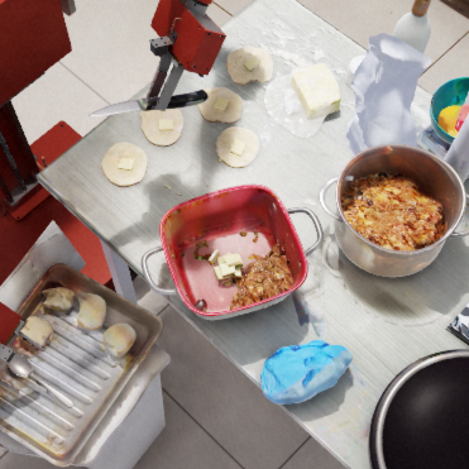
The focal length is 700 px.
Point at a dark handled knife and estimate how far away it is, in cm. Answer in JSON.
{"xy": [128, 108], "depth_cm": 125.9}
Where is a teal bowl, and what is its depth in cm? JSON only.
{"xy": [445, 113], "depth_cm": 147.5}
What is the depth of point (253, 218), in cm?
142.9
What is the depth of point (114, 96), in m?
2.768
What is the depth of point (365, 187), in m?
1.400
